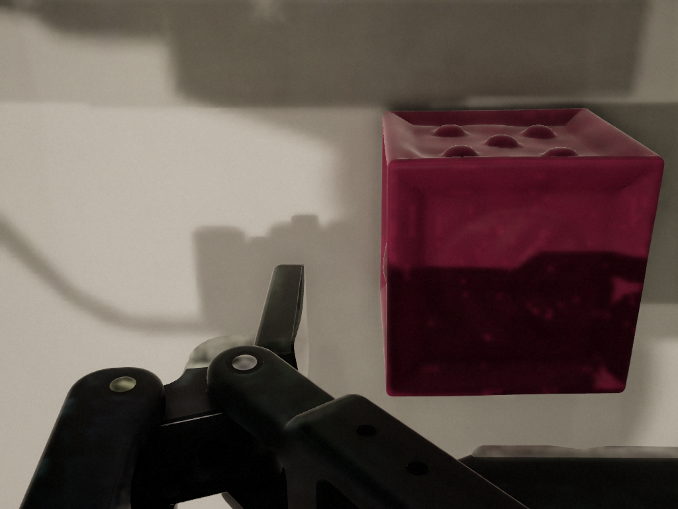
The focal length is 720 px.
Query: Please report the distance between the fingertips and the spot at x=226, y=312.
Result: 81 millimetres.
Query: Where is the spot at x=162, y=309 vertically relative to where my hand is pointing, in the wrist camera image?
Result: 28 millimetres down.
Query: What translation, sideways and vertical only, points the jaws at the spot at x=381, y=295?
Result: 24 millimetres left / 18 millimetres down.
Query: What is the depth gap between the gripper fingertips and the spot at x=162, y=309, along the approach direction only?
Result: 31 millimetres.
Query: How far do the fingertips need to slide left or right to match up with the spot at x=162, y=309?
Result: 89 millimetres left.
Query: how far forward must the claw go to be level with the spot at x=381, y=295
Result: 23 millimetres.
